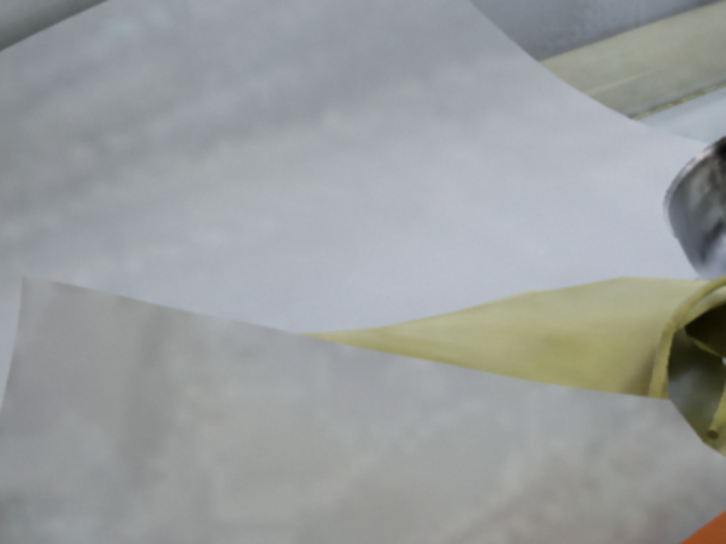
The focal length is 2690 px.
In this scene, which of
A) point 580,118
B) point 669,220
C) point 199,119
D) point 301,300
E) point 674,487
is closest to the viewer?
point 674,487

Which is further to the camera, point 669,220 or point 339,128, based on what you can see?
point 339,128

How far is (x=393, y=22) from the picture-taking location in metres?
0.738

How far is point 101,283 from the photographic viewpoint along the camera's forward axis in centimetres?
63.4

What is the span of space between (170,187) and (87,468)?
0.234 metres

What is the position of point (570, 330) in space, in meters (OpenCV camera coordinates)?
(0.038, 0.011, 0.488)

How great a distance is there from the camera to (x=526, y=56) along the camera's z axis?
0.753 m

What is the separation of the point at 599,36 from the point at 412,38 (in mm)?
133

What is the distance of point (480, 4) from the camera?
2.637ft

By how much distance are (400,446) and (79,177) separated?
0.230 meters

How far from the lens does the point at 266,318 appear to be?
0.616 m

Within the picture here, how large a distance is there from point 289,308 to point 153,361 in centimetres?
16.2

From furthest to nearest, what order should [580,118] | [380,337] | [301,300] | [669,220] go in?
[580,118] > [301,300] > [669,220] > [380,337]

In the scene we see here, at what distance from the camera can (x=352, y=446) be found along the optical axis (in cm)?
45.1

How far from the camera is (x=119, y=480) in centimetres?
44.5

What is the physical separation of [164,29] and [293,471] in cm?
26.3

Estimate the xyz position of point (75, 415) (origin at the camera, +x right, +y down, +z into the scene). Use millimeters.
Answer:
(-48, 24, 452)

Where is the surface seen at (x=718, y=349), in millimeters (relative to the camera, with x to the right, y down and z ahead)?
(68, 15, 515)

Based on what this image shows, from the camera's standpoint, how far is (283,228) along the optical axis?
670mm

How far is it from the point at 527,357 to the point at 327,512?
5.5 centimetres

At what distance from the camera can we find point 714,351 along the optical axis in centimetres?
51.5

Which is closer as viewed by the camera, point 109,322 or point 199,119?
point 109,322
